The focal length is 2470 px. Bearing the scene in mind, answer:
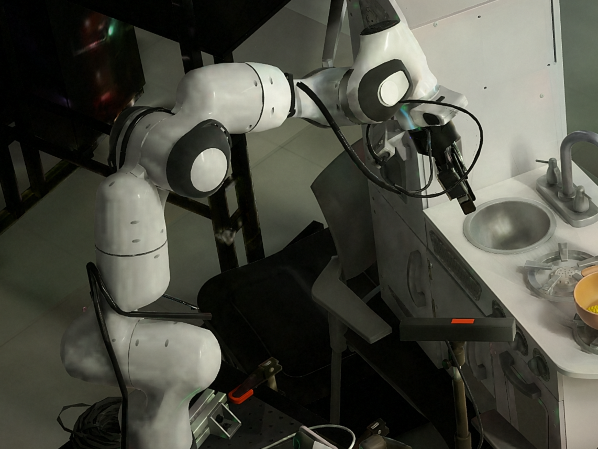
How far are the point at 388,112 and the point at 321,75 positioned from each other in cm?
14.0

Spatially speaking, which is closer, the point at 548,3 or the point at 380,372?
the point at 548,3

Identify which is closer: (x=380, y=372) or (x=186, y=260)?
(x=380, y=372)

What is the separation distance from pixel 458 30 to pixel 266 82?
1.951 ft

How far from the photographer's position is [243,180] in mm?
5440

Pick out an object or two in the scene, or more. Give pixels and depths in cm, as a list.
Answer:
- tap spout (566, 144): 432.4 cm
- toy sink basin (504, 223): 445.0 cm

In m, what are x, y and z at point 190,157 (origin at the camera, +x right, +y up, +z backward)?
(-0.161, 0.099, -3.661)

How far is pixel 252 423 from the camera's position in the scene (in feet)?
13.908

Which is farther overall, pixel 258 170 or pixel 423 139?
pixel 258 170

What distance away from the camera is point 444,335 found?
3.829m

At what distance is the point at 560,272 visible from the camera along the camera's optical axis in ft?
13.916

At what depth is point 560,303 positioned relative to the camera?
419.2 cm

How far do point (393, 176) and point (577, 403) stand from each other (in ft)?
2.111

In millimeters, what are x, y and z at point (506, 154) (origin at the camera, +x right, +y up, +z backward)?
(375, 126, -4462)

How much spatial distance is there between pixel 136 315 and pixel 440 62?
82.5 cm

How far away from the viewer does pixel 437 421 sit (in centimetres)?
463.1

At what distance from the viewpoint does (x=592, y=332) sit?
13.524 feet

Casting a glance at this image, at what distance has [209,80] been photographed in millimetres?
3733
